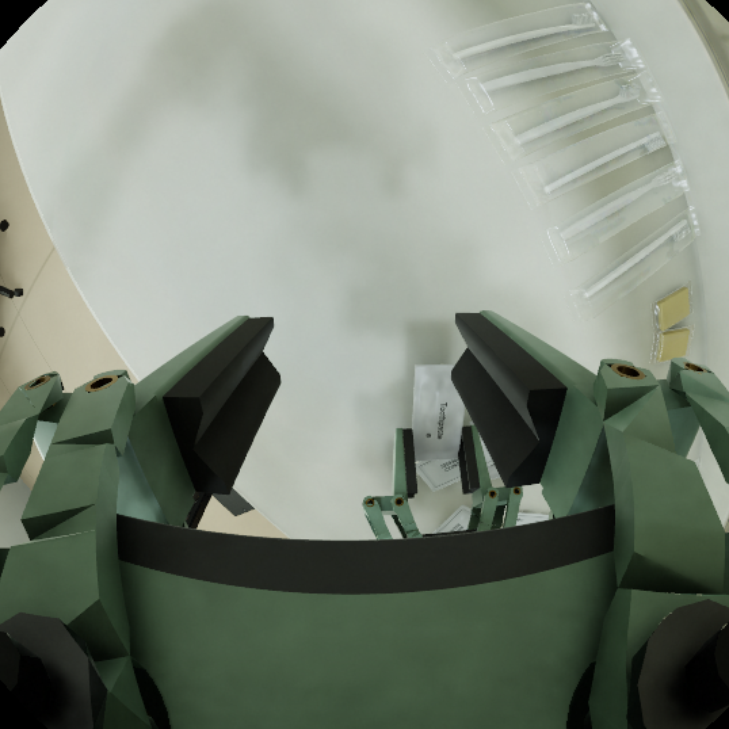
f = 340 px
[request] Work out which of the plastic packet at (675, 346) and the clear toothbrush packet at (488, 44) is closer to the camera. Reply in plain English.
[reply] That's the clear toothbrush packet.
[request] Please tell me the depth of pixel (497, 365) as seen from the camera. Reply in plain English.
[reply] The camera is 0.063 metres from pixel (497, 365).
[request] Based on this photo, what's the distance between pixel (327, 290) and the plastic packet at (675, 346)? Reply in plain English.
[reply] Just about 0.378 metres.
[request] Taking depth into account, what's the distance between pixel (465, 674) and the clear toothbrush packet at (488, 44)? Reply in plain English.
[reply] Roughly 0.320 metres in a straight line.
